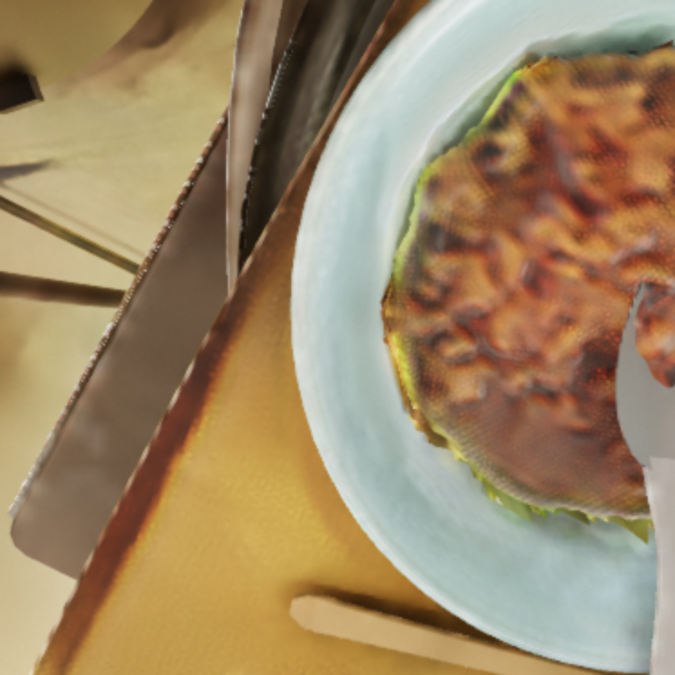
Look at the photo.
From where the picture was taken, the spoon located at (x=652, y=429) is about 23.1 cm away.
From the viewpoint of this photo, point (x=187, y=89) is 105.7 cm away.
Looking at point (x=28, y=286) and point (x=666, y=330), the one further back is point (x=28, y=286).
Of point (x=362, y=96) and point (x=257, y=447), nearest the camera position is point (x=362, y=96).
Point (x=590, y=404) appears at a camera distance of 23.7 cm.
The depth of point (x=346, y=473) is 21.2 cm.
